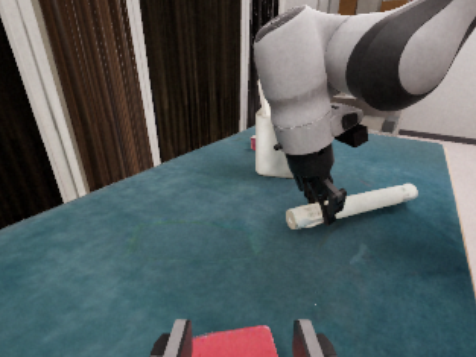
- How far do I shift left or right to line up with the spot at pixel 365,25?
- Right 0.134 meters.
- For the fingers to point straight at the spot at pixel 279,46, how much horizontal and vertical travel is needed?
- Right 0.045 meters; up 0.181 meters.
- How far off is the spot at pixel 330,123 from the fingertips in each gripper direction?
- Right 0.128 meters; up 0.091 meters; forward 0.263 meters.
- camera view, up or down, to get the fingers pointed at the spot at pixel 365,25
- Up.
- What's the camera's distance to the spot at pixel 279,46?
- Around 0.290 meters.
